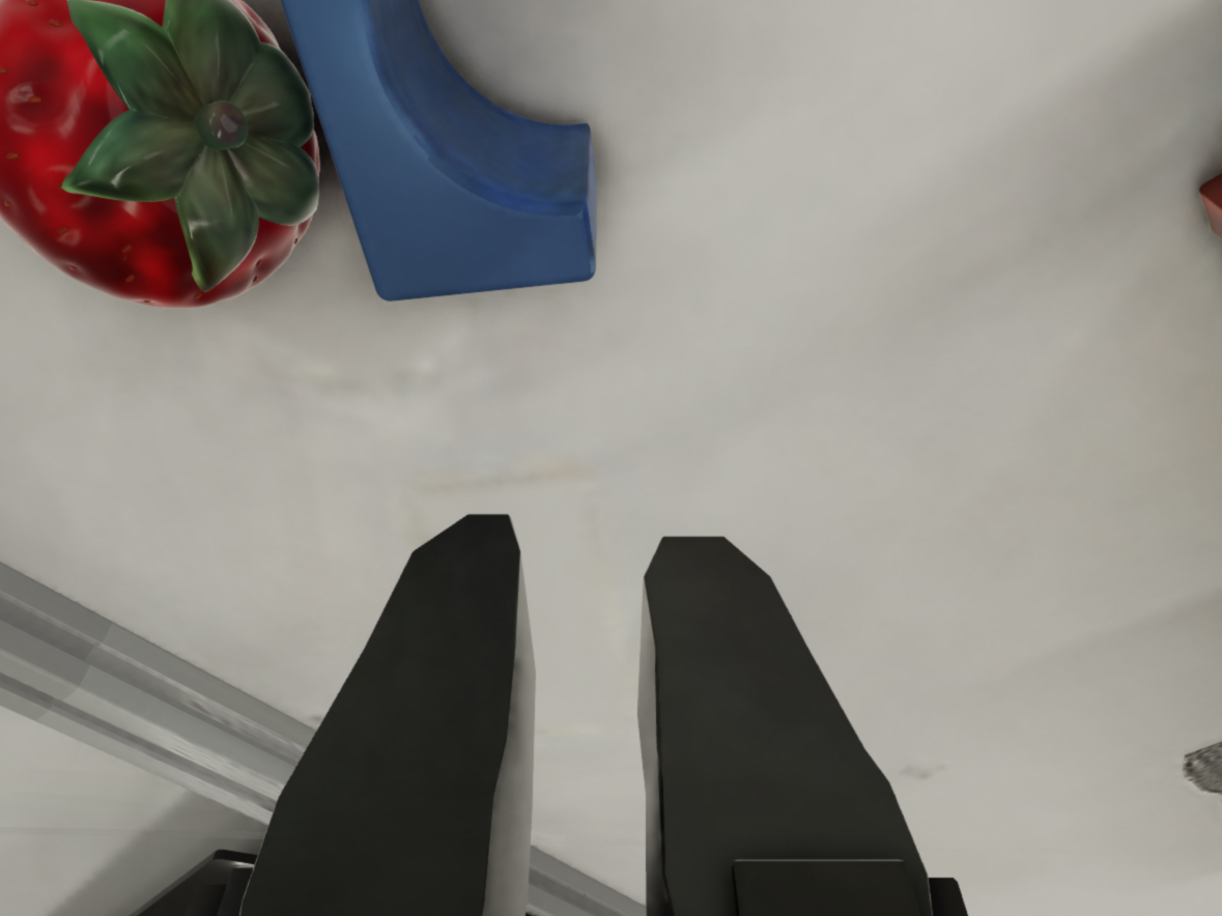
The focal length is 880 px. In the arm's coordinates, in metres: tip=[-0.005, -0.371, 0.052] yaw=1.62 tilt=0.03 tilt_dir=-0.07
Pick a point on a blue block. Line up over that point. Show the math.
Blue block: pixel (451, 174)
Spot straight below the gripper: (594, 279)
Error right in the image ≈ -0.017 m
Error up in the image ≈ 0.030 m
Image right, in the arm's axes = (cos(yaw), sin(yaw)) = (cos(1.62), sin(1.62)) = (-0.049, 0.999)
Image up, in the arm's axes = (-sin(yaw), cos(yaw)) = (-0.999, -0.049)
Move = error right · image right + error up · image up = -0.017 · (-0.049, 0.999) + 0.030 · (-0.999, -0.049) = (-0.029, -0.018) m
New position = tip + move = (-0.005, -0.371) + (-0.029, -0.018) = (-0.034, -0.389) m
Length of the move = √((-0.029)² + (-0.018)²) = 0.034 m
Lined up to begin with (within 0.02 m)? 0.034 ≥ 0.02, so no
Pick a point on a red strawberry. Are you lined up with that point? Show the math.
Red strawberry: pixel (85, 94)
Spot straight below the gripper: (594, 279)
Error right in the image ≈ -0.053 m
Error up in the image ≈ 0.041 m
Image right, in the arm's axes = (cos(yaw), sin(yaw)) = (cos(1.62), sin(1.62)) = (-0.049, 0.999)
Image up, in the arm's axes = (-sin(yaw), cos(yaw)) = (-0.999, -0.049)
Move = error right · image right + error up · image up = -0.053 · (-0.049, 0.999) + 0.041 · (-0.999, -0.049) = (-0.038, -0.055) m
New position = tip + move = (-0.005, -0.371) + (-0.038, -0.055) = (-0.043, -0.426) m
Length of the move = √((-0.038)² + (-0.055)²) = 0.067 m
Lined up (within 0.02 m)? 0.067 ≥ 0.02, so no
